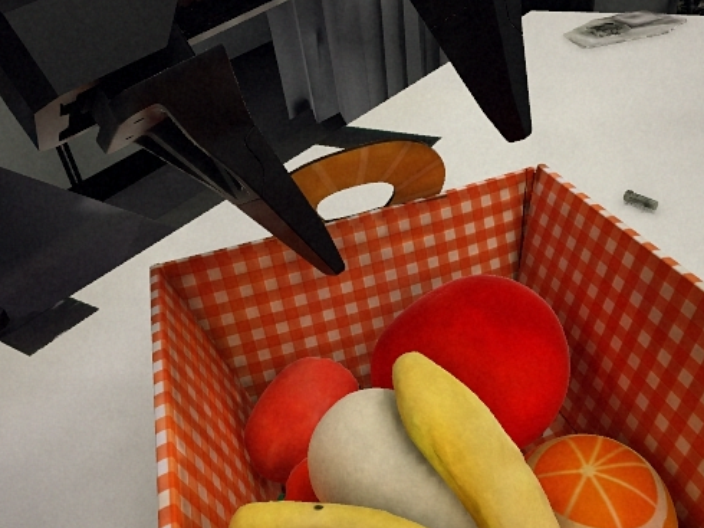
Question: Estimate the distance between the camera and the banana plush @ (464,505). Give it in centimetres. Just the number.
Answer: 16.1

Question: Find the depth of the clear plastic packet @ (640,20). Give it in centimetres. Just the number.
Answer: 81.3

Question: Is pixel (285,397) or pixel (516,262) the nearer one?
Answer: pixel (285,397)

